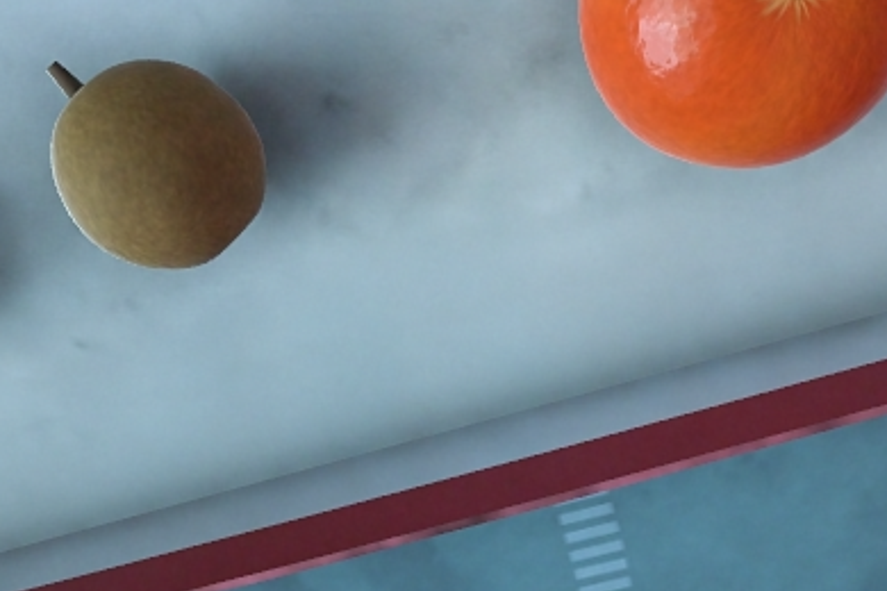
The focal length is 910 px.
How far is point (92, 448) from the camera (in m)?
0.163
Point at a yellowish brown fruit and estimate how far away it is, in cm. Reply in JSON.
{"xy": [133, 182], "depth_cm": 11.5}
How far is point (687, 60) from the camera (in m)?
0.106
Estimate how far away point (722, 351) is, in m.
0.156
